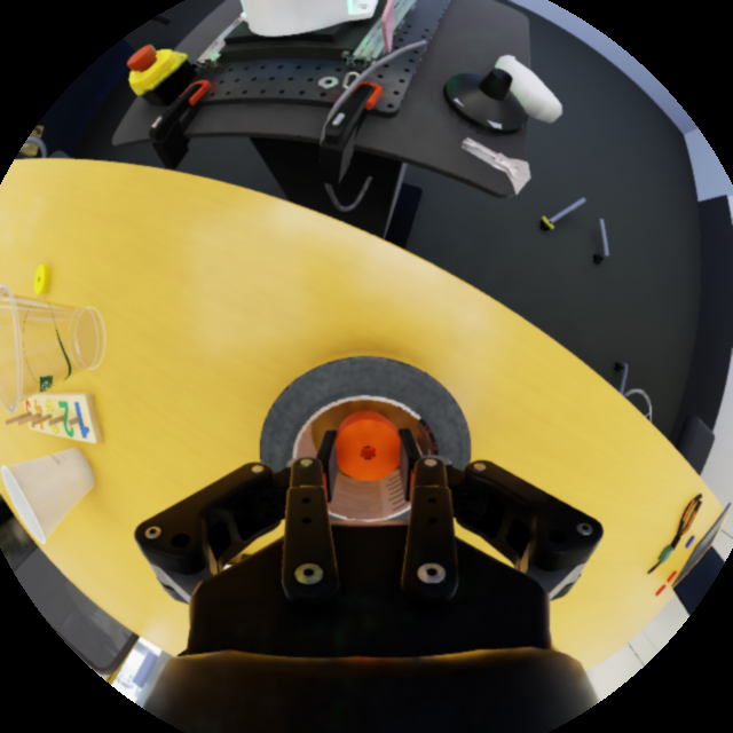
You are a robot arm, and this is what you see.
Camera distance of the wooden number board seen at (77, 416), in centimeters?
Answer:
Estimated at 17.9 centimeters.
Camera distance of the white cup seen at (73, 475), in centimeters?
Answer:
Estimated at 16.8 centimeters.
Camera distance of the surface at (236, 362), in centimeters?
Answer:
Estimated at 18.4 centimeters.
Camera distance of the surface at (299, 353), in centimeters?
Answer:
Estimated at 18.3 centimeters.
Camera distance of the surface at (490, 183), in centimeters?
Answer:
Estimated at 23.5 centimeters.
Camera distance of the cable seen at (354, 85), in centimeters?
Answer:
Estimated at 17.8 centimeters.
